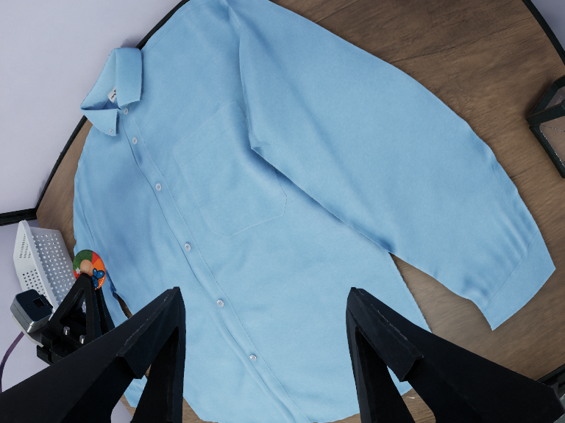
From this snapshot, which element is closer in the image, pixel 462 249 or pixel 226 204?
pixel 462 249

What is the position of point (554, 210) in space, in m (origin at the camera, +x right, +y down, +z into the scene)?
(0.291, -0.001, 0.185)

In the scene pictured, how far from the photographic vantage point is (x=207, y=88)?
0.300 meters

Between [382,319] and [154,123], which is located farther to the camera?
[154,123]

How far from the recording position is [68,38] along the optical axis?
10.14 inches

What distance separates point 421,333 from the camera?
5.7cm

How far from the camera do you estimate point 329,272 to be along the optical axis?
28.1 cm

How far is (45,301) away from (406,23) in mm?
529

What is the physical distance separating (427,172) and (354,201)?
0.254ft

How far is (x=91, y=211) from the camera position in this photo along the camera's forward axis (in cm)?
42.6

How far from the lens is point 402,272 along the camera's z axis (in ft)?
0.842

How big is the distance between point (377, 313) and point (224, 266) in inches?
10.95

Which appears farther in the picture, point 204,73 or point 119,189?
point 119,189

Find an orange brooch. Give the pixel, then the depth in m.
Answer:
(86,258), 0.223 m

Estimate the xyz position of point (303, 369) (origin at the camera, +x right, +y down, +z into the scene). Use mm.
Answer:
(27, 206, 311)

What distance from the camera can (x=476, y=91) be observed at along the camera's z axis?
0.668 feet

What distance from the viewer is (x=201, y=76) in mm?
303

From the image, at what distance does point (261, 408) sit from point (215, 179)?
0.358m
